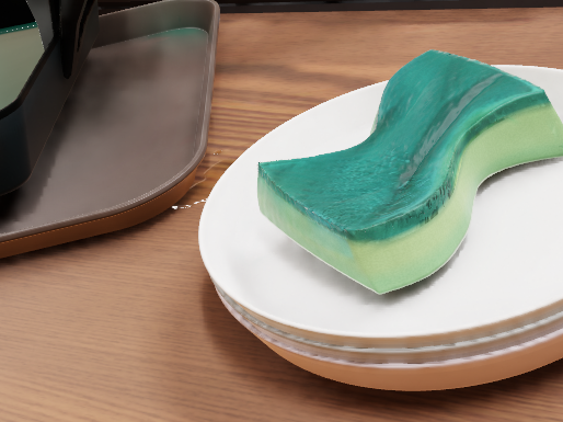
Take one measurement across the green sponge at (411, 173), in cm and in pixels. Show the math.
Actual size: about 11.5 cm
Edges: (301, 247), (541, 88)
Size in pixels = sqrt((541 - 301)^2 + (247 - 88)^2) = 288 px
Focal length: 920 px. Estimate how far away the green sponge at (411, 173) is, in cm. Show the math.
Depth = focal length * actual size / size in pixels = 920 * 11.5 / 288 = 36.7 cm
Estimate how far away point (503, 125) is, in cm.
36.3
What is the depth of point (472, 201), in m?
0.35
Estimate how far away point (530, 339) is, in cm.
28.0
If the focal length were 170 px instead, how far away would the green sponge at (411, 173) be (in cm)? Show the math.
Depth = focal length * actual size / size in pixels = 170 * 11.5 / 288 = 6.8 cm
